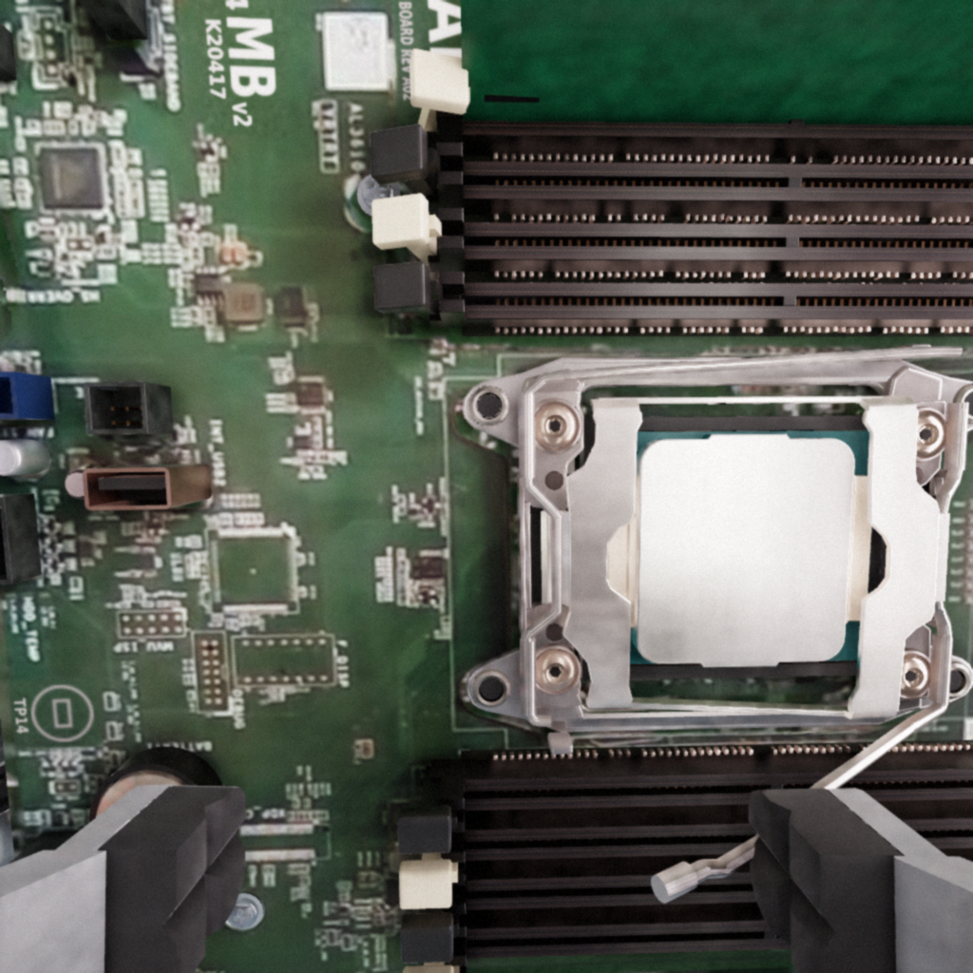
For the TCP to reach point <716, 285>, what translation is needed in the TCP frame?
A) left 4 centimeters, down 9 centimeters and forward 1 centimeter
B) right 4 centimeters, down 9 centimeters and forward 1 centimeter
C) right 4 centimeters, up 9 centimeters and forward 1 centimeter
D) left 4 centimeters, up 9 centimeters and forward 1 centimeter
C
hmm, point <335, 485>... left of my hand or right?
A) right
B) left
B
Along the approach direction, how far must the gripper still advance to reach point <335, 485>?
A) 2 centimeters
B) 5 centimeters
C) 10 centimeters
A
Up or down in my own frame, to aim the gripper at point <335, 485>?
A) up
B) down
A
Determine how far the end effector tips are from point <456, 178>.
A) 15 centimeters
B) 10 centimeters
B
